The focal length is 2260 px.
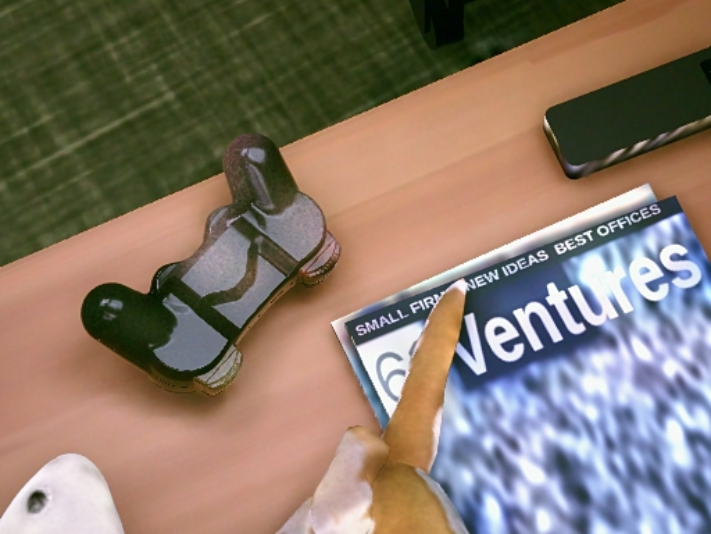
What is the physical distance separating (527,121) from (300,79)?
0.58 m

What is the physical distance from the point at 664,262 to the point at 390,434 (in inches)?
7.51

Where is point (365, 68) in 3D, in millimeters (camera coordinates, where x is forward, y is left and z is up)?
(1902, -9, 167)

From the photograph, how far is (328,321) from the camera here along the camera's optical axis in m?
1.29

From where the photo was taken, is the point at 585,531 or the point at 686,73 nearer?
the point at 585,531

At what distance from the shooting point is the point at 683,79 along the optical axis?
1332 millimetres

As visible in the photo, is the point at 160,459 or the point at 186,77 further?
the point at 186,77

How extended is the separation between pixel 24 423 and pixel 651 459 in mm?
352

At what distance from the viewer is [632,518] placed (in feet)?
4.02

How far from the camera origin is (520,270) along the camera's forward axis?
1290 millimetres

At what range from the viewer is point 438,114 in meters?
1.35

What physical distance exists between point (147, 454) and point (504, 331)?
8.35 inches

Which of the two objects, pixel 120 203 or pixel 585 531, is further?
pixel 120 203

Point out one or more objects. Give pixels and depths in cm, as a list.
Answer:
- black gamepad (211,326): 124.8 cm
- magazine (550,235): 130.5 cm
- black remote control (636,118): 132.2 cm

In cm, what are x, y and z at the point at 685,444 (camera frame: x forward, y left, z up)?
(124.2, -18.2, -9.8)

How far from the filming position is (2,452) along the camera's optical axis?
1.26 meters

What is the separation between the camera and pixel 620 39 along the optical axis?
1367 millimetres

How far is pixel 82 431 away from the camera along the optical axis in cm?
126.9
